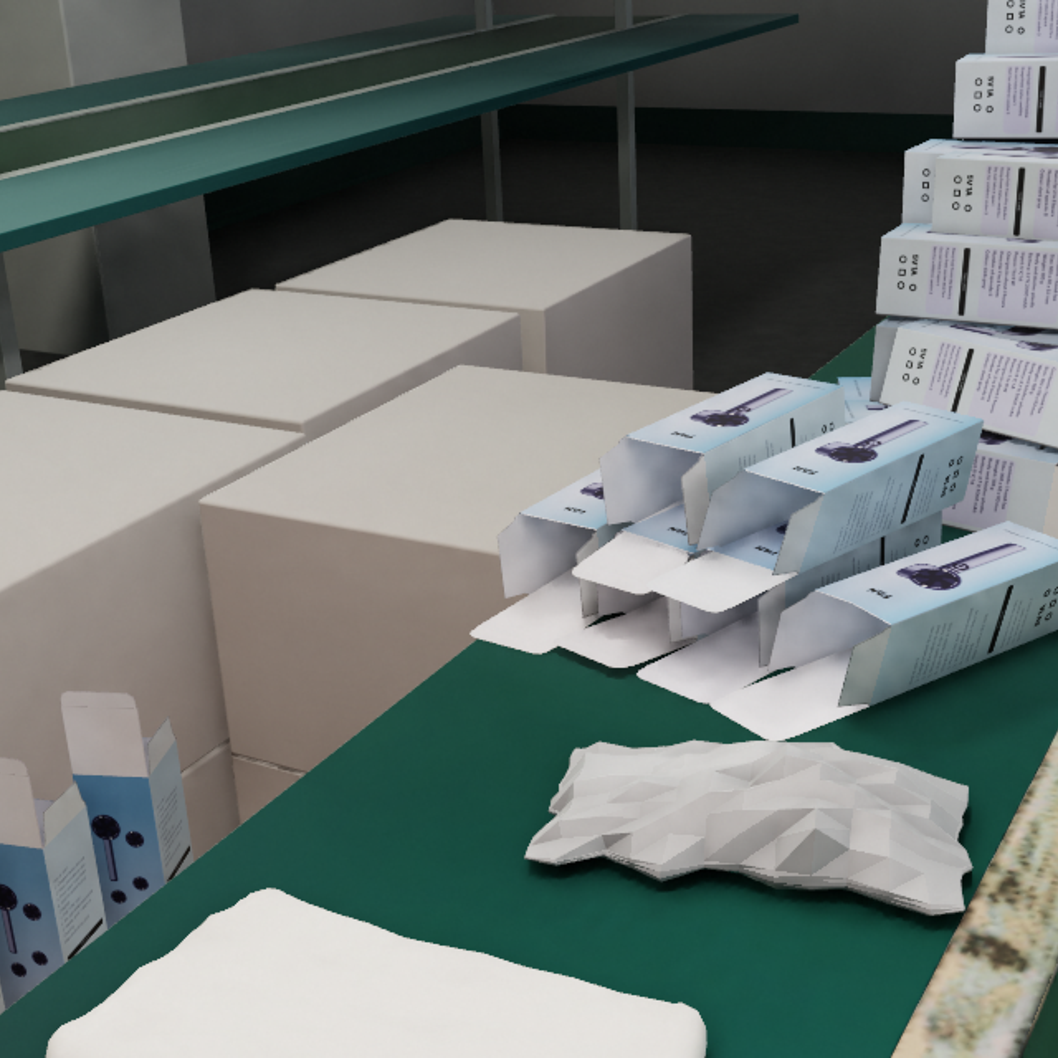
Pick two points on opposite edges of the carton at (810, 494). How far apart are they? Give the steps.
True size ~ 6.9 cm
Edge pixels: (789, 449), (838, 555)
Size in pixels = sqrt((838 - 789)**2 + (555 - 449)**2) = 117 px
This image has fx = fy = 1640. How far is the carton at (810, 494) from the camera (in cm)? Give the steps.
Depth = focal length * true size / size in pixels = 1640 * 6.9 / 117 = 96.7 cm
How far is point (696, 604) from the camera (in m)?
0.91
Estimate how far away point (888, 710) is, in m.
0.90
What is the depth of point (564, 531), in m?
1.09
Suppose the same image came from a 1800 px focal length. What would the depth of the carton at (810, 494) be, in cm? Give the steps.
Depth = focal length * true size / size in pixels = 1800 * 6.9 / 117 = 106.2 cm
